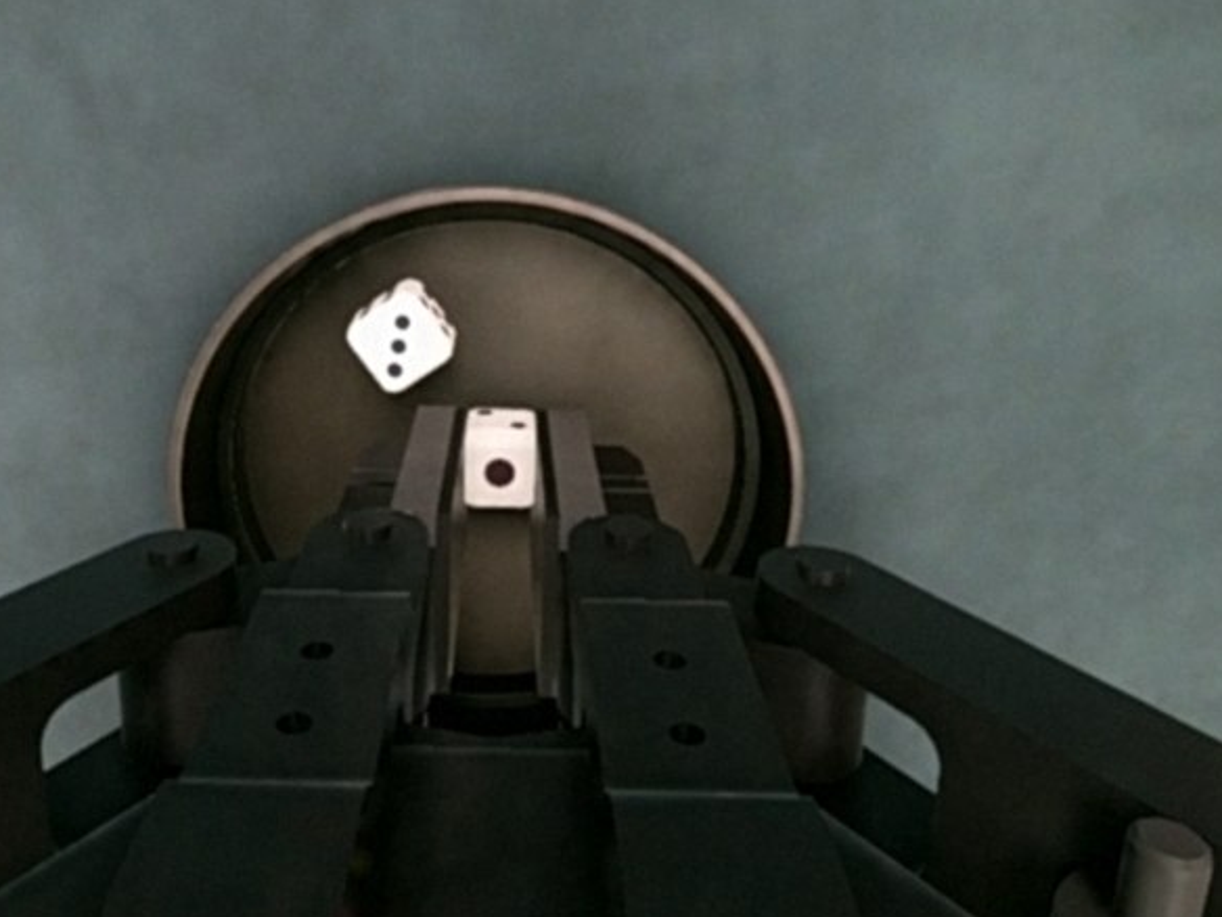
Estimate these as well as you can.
Operator: Any idea how wide the white die at (383, 340) is, in mm?
Robot: Roughly 13 millimeters.
Operator: Looking at this photo, what's the depth of the white die at (383, 340), in mm?
Robot: Depth: 149 millimeters.
